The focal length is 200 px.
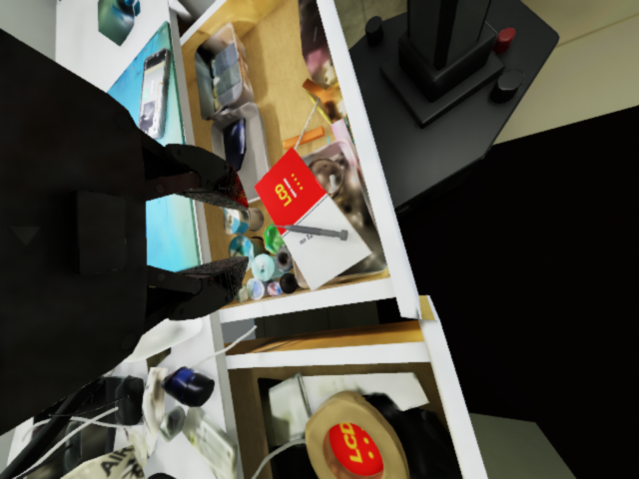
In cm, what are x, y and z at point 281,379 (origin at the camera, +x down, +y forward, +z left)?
(22.8, 32.6, 6.2)

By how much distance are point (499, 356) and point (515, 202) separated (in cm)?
55.1

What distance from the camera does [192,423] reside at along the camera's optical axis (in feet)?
0.900

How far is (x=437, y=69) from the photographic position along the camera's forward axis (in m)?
0.485

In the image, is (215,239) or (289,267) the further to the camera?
(215,239)

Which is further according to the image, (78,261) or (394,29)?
(394,29)

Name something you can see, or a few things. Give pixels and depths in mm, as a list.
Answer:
- dark green box [118, 12]: 386 mm
- tray [206, 105]: 404 mm
- brown tape roll [319, 422]: 266 mm

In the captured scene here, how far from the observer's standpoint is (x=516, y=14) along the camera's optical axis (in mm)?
518

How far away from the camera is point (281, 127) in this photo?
14.01 inches

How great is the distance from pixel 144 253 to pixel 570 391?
1.132 meters

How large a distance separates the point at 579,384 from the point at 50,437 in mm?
1230

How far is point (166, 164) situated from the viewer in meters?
0.098

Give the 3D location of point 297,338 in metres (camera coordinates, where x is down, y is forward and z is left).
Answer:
(0.150, 0.303, 0.034)

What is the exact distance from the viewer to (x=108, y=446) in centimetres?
36.2

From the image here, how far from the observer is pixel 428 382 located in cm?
24.2

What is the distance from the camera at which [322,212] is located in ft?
0.829

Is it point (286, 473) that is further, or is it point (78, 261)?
point (286, 473)

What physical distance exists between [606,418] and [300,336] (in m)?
1.016
